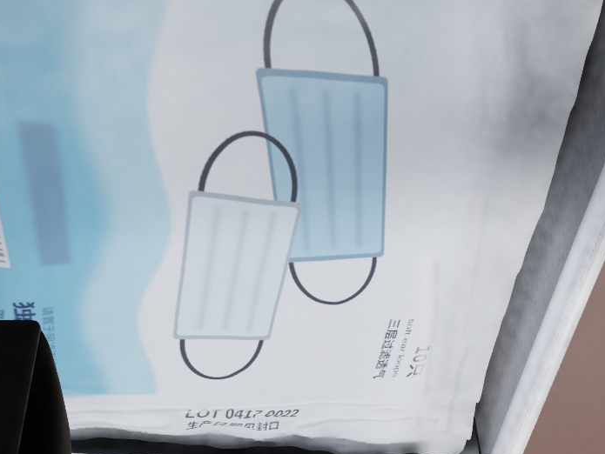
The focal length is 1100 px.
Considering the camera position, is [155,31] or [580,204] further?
[580,204]

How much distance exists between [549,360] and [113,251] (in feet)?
0.350

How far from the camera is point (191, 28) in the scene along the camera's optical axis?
22.5 centimetres

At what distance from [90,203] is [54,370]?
152 millimetres

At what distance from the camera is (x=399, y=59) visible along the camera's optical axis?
231mm

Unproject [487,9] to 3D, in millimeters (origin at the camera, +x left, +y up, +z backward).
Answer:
(-38, 45, -226)

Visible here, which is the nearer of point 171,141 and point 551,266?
point 171,141

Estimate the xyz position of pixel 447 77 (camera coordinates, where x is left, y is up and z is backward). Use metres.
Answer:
(-0.031, 0.032, -0.235)

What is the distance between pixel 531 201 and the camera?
0.852ft

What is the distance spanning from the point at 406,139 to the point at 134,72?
0.062 meters

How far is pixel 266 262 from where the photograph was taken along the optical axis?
26.6 cm

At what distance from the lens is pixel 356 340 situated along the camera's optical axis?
28.6cm

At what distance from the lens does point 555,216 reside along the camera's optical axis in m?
0.263

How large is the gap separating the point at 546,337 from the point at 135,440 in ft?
0.410

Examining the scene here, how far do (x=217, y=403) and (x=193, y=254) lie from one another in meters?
0.056

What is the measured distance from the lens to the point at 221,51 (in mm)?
229

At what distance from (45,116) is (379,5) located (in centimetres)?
7.5

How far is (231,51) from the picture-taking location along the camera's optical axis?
0.751ft

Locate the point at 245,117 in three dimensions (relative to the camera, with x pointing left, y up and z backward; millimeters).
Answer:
(12, 24, -239)

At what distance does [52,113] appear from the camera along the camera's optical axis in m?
0.235
